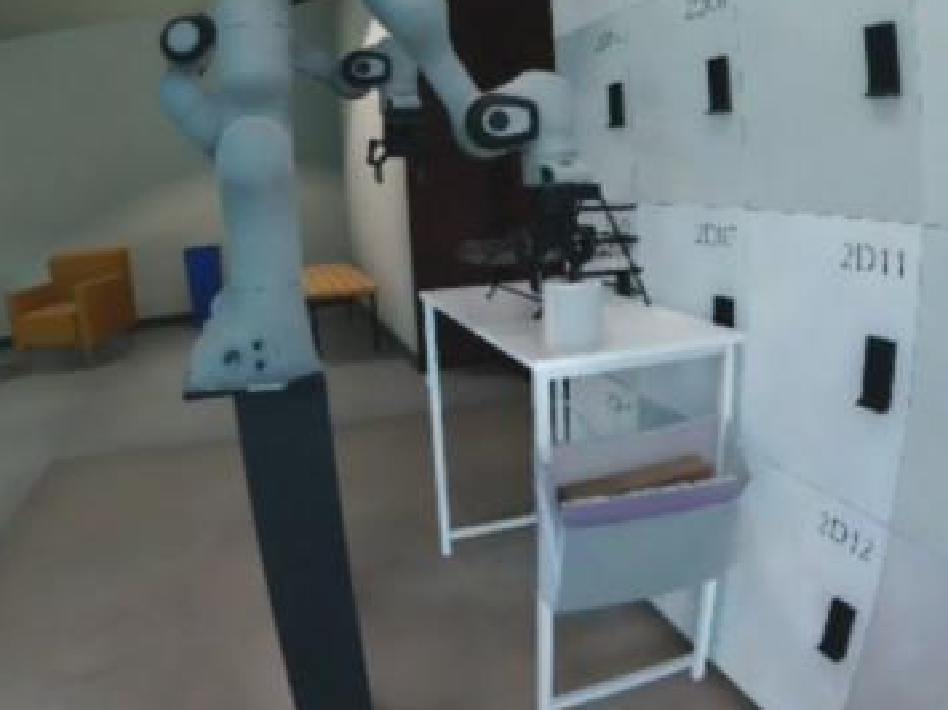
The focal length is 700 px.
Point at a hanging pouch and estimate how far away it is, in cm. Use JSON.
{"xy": [575, 572], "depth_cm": 105.0}
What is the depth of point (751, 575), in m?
1.208
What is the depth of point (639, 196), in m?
1.457
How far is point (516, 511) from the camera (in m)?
2.196
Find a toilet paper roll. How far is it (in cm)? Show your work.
Pixel: (575, 310)
Edge pixels: (571, 283), (571, 352)
Size in pixels = 352 − 283 = 69 px
Actual size ≈ 10.8 cm
Depth = focal length × actual size ÷ size in pixels = 700 × 10.8 ÷ 69 = 109.6 cm
